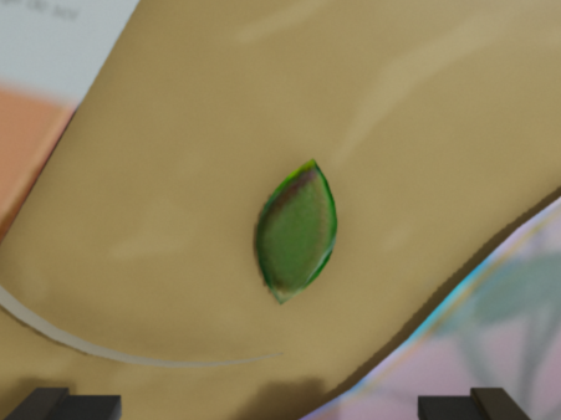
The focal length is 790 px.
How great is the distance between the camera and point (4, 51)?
0.17m

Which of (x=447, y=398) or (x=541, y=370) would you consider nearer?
(x=447, y=398)

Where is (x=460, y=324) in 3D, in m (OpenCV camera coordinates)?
(0.039, 0.025, 0.167)

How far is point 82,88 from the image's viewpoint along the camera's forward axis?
166 millimetres

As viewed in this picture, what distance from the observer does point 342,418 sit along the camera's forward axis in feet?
0.56

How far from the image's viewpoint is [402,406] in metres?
0.17

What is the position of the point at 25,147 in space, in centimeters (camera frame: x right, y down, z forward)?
(-5.4, -1.3, 16.8)

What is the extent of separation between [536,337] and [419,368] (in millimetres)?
26

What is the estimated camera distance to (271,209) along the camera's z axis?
16.9cm

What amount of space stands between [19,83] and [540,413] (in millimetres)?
132

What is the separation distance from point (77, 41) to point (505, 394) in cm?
11.1

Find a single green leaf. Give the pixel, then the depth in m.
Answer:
(282, 247), 0.170 m

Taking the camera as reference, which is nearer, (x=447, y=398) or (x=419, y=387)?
(x=447, y=398)

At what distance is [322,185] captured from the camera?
16.8 cm

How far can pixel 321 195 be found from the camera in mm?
168

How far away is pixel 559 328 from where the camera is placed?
0.17 metres

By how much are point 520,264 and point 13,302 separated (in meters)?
0.11
